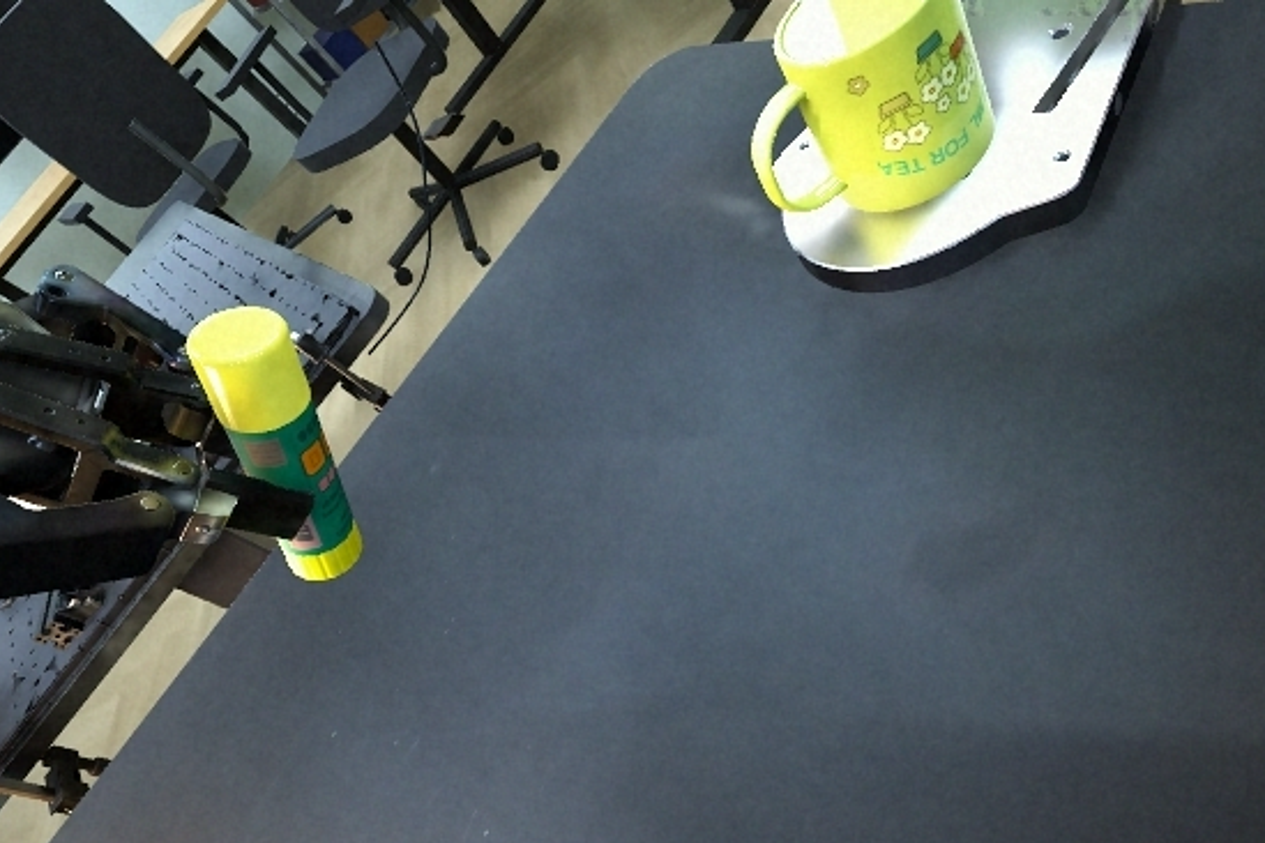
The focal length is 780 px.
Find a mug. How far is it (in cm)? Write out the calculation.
Pixel: (872, 100)
Endpoints: (765, 107), (990, 107)
Size in the image = 990 − 765 = 225 px
Actual size ≈ 11.5 cm
Distance from the camera = focal length × actual size / size in the image = 780 × 11.5 / 225 = 39.9 cm
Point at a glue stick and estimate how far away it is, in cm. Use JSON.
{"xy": [307, 464], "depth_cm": 27.4}
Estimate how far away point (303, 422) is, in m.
0.264
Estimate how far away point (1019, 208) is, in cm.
37.7
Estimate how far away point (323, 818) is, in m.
0.459
